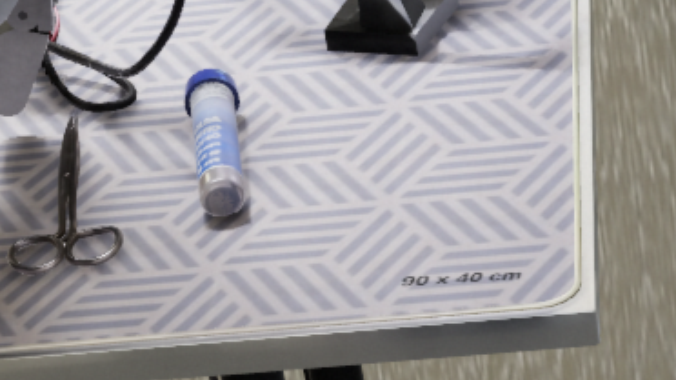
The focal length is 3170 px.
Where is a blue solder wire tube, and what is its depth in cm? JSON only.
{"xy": [217, 159], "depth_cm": 153.4}
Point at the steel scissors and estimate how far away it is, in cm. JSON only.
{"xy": [64, 180], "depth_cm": 157.7}
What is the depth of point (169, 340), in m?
1.443
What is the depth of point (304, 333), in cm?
142.9
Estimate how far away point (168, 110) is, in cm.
163.2
